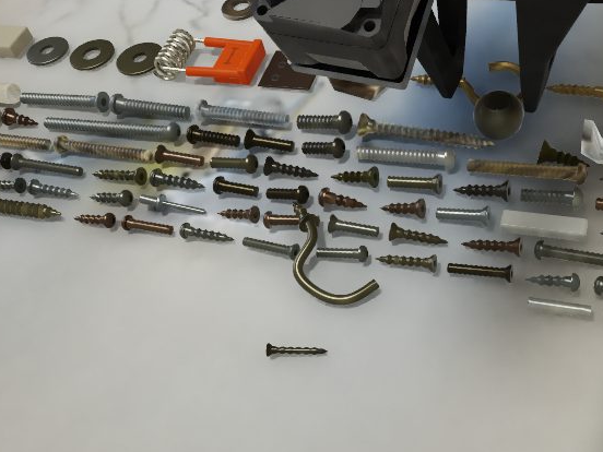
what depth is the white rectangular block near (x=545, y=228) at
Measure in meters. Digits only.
0.239
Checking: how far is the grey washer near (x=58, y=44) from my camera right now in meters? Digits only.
0.365
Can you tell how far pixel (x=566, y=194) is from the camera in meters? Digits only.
0.244
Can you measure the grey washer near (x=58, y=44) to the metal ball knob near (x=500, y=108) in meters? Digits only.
0.205
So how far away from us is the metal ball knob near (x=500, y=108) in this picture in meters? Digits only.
0.274
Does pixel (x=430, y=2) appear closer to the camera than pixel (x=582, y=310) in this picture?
yes
